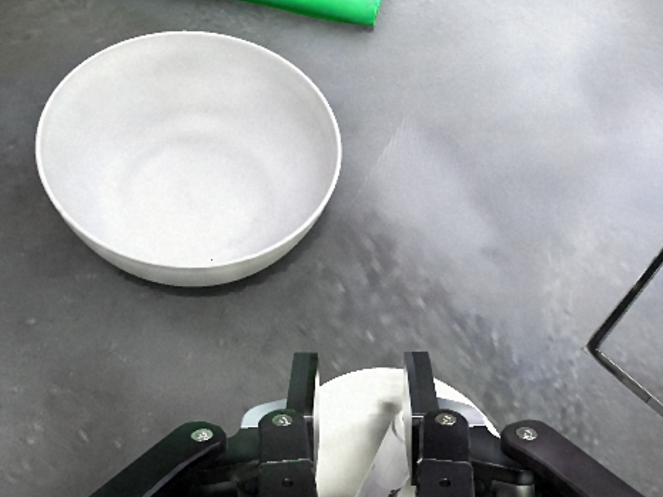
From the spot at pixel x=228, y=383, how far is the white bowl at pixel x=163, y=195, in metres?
0.130 m.

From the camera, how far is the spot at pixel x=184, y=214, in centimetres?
45.3 cm.

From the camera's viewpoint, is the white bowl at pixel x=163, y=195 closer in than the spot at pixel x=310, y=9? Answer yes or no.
Yes.

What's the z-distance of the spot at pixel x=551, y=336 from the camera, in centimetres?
45.5 cm.

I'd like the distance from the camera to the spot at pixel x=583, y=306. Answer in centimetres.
47.0 cm.

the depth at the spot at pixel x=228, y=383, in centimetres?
41.1 cm.

